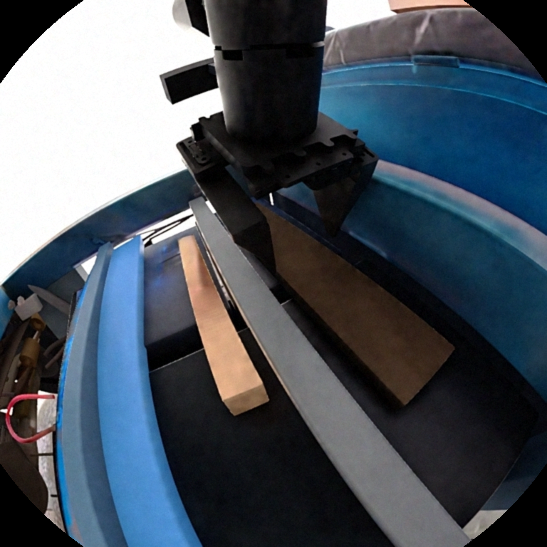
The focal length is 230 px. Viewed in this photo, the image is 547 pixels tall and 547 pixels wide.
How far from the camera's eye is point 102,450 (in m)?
0.094

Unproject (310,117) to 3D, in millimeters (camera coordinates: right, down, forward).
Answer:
(20, -84, 102)

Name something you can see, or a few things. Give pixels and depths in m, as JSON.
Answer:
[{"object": "pink jumper wire", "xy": [44, 396], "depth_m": 0.128}, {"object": "brown rectangular block", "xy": [352, 299], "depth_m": 0.161}, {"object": "narrow wooden strip", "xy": [233, 368], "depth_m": 0.118}]

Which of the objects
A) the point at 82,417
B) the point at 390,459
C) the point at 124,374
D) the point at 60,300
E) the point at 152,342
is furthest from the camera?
the point at 60,300

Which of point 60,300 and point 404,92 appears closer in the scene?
point 404,92

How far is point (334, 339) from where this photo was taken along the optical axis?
15.0 cm

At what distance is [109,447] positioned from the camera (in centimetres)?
9.7

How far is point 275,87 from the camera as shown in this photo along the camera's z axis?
3.14 inches

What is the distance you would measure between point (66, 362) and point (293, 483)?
0.235 metres

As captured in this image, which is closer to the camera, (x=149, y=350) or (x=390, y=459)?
(x=390, y=459)

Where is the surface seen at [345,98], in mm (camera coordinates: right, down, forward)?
(94, -230, 230)

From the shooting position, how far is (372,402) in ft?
0.381

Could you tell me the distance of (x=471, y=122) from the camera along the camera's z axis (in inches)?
4.53

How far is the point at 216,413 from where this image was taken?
0.127 meters

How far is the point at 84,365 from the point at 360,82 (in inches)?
15.80

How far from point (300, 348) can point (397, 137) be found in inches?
9.63

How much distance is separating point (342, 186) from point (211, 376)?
0.545 ft

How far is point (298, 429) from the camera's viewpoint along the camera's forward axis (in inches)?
4.40
